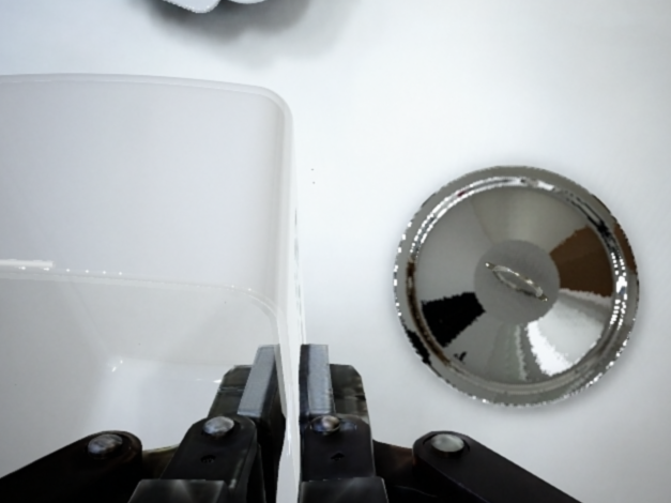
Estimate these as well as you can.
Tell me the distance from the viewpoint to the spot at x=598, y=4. 29.0cm
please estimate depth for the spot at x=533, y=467 25.8cm
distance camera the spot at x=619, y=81 28.4cm
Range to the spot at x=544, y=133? 28.1cm
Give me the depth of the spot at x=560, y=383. 26.1cm
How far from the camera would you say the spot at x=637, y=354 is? 26.4cm
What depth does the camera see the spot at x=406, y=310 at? 26.7cm
